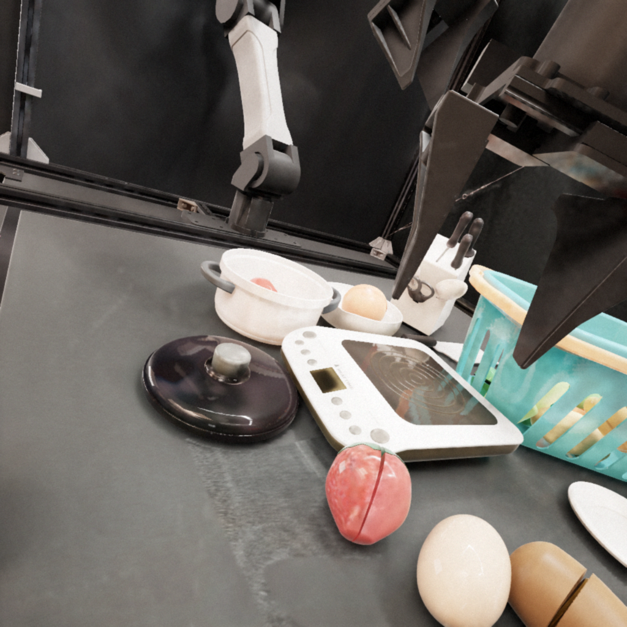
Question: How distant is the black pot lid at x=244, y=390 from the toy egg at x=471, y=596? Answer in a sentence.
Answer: Going straight from the toy egg at x=471, y=596 to the black pot lid at x=244, y=390 covers 0.169 meters.

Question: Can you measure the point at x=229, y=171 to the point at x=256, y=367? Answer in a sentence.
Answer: The point at x=229, y=171 and the point at x=256, y=367 are 0.605 meters apart.

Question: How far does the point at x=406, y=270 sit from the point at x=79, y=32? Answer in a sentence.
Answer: The distance separating the point at x=79, y=32 and the point at x=406, y=270 is roughly 0.651 meters.

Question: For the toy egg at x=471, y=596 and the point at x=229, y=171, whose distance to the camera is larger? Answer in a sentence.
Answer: Checking the toy egg at x=471, y=596 against the point at x=229, y=171, the farther from the camera turns out to be the point at x=229, y=171.

